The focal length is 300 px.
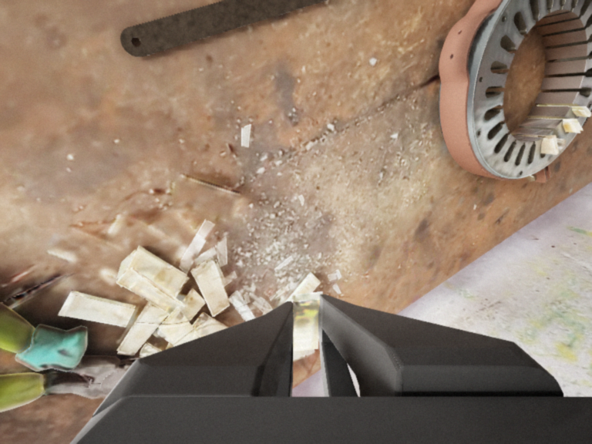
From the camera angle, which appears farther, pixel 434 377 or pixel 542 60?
pixel 542 60

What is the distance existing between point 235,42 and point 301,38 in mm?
38

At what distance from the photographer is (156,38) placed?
0.141 metres

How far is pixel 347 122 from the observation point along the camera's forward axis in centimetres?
19.6

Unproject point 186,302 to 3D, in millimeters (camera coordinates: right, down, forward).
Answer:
(-71, 52, 192)

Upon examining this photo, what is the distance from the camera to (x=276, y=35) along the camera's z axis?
0.162 metres

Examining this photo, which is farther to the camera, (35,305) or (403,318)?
(35,305)

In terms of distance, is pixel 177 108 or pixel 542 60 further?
pixel 542 60

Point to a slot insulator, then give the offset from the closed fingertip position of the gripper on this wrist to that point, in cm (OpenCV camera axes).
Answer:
(175, 333), offset (-8.0, 3.5, 7.5)

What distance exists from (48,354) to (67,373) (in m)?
0.028

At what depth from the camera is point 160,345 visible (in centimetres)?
20.0

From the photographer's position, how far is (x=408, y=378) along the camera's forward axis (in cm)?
3.5

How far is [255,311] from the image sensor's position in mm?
220

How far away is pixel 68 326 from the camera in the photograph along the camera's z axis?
0.567 ft

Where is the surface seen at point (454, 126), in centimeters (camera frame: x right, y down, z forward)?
(11.2, -6.8, 21.2)

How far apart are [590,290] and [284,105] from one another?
37.4cm

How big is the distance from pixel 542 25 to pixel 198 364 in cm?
31.9

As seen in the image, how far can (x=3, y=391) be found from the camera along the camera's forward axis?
6.15 inches
